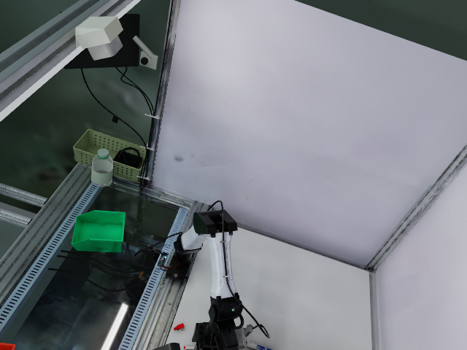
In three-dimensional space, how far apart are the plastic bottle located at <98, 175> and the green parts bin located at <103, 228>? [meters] 0.23 m
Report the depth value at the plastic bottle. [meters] 1.66 m
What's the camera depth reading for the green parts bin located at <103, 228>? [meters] 1.57 m
